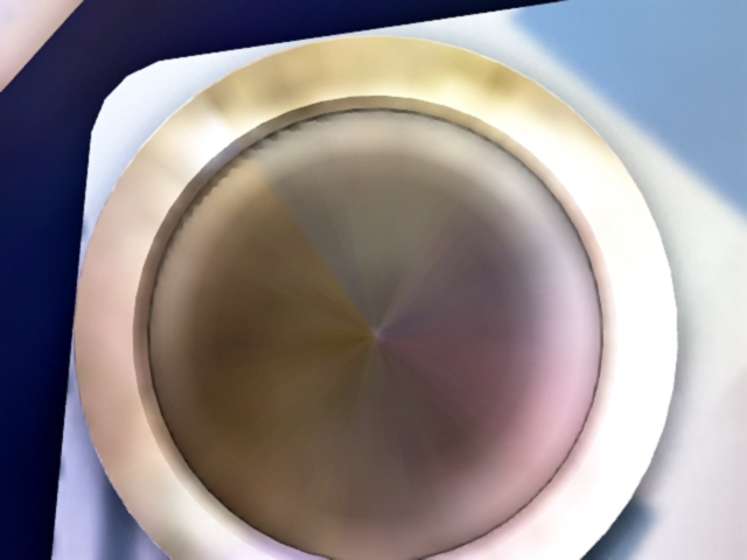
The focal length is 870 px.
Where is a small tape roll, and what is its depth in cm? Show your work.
Position in the image: (410, 253)
Edge pixels: (76, 297), (674, 297)
Size in pixels = 674 - 76 = 598 px
True size ≈ 5.2 cm
Distance = focal length · true size / size in pixels = 870 · 5.2 / 598 = 7.6 cm
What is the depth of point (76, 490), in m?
0.084
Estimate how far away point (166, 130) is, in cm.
7.5
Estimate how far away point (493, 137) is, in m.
0.077
